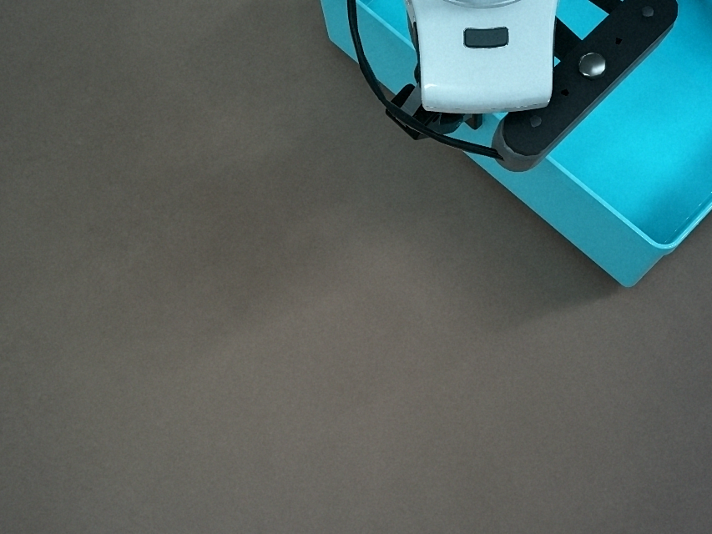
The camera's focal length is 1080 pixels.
Does the gap between the lens and pixel (295, 138) exceed 50 centimetres?

yes

What's the camera depth reading for pixel (631, 417)? Tell me briefly.

About 76.8 centimetres from the camera.

What is the distance between the camera and pixel (219, 57)? Tell me briefly.

87.6 centimetres, roughly.

If I'm looking through this camera, how far away is pixel (627, 71)? Tell me briefly.

56.4 centimetres.

From this vantage point, how far off is pixel (136, 423)? Tell me briefly.

79.2 centimetres.

Along the viewing direction, how far away is pixel (401, 193)? Answer in a sentence.

Its depth is about 83.0 centimetres.

Report the depth value at pixel (511, 267). Answer in a sentence.

That's 80.7 centimetres.

